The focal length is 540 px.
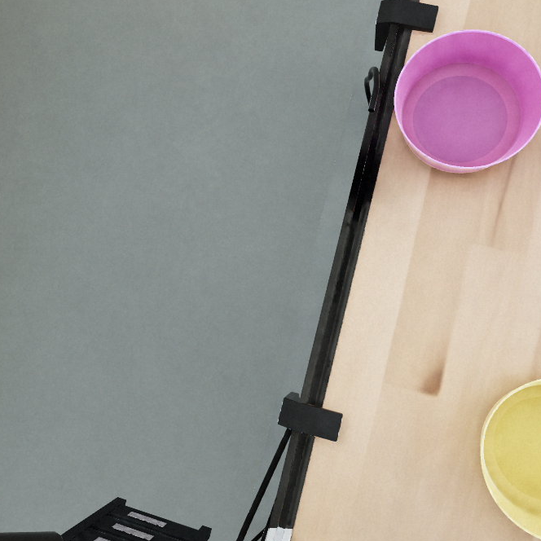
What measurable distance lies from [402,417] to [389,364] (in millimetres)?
45

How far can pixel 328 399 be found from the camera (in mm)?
465

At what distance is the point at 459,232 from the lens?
18.23 inches

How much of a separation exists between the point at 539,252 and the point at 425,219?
9.7 cm

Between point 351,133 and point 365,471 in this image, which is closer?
point 365,471

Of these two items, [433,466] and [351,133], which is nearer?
[433,466]

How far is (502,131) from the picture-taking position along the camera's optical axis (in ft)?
1.52

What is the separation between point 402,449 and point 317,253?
0.91 meters

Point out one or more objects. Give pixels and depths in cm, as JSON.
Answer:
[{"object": "purple bowl", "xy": [489, 111], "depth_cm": 46.8}]

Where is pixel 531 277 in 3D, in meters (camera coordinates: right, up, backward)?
(0.219, -0.006, -0.449)

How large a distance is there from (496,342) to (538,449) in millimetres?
89

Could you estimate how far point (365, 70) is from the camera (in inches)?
54.12

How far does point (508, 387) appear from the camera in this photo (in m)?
0.44

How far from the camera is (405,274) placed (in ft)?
1.53

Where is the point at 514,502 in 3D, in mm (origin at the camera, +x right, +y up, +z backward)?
(192, -183, -424)

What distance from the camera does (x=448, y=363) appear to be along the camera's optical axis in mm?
452

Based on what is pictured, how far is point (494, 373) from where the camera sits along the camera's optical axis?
445 mm
